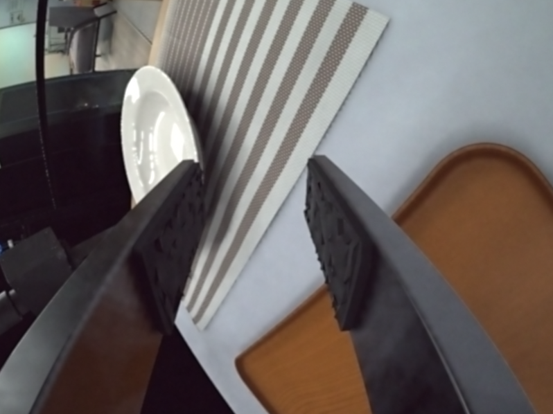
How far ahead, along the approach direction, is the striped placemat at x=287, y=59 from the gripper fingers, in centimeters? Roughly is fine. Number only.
10
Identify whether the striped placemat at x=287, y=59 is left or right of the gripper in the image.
right
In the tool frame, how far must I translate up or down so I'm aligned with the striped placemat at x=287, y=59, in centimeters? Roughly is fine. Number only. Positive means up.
5
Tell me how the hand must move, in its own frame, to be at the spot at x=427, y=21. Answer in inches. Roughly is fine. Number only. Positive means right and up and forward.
3, 3, 2
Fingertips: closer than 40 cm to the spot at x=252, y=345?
yes
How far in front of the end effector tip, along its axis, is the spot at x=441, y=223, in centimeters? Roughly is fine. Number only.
2
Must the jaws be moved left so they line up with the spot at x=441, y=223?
no
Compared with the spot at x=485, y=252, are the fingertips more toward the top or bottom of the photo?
top
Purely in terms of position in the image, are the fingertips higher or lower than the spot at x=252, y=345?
higher
